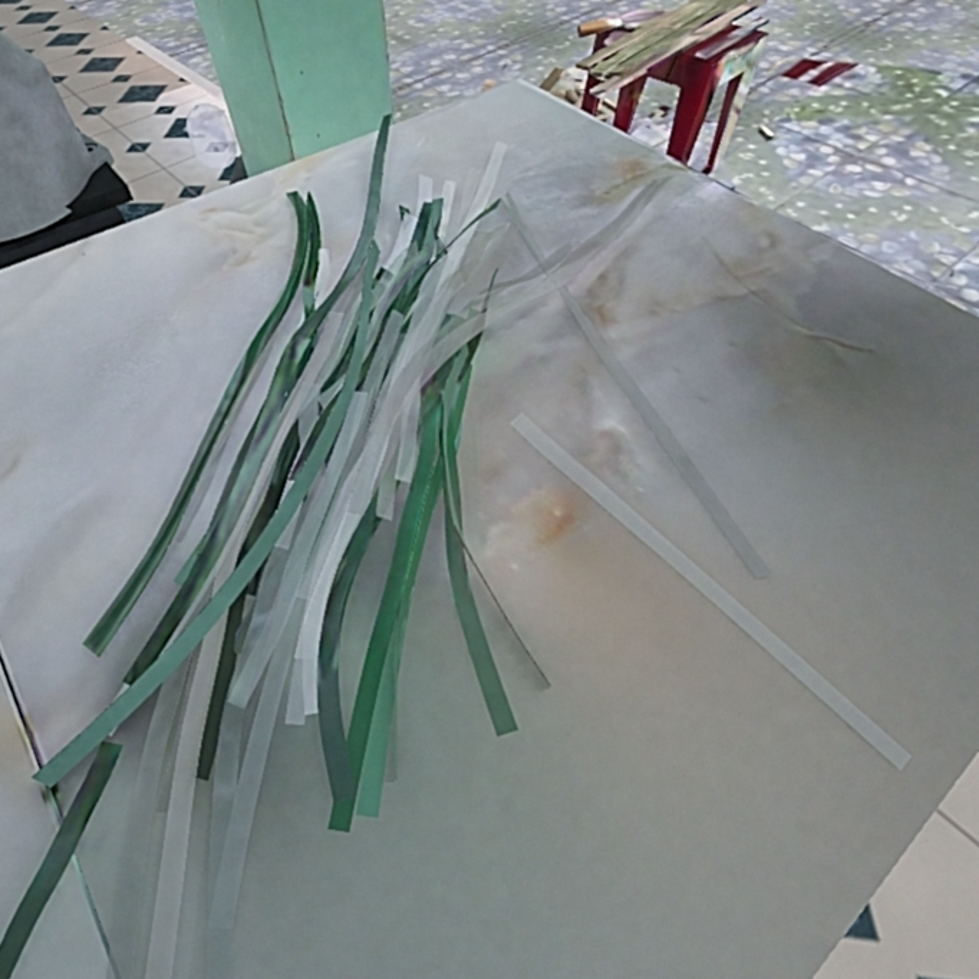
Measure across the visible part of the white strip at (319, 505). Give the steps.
True size ≈ 17.5 cm
Endpoints: (248, 701), (361, 392)
Size in pixels = √((361 - 248)² + (701 - 392)²) = 329 px
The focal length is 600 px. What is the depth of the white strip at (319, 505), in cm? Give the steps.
Distance = focal length · true size / size in pixels = 600 · 17.5 / 329 = 31.9 cm
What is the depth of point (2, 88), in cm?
41.9
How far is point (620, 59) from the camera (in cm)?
136.1
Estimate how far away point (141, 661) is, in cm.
26.1
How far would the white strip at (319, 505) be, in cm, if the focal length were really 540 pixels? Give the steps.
Distance = focal length · true size / size in pixels = 540 · 17.5 / 329 = 28.7 cm
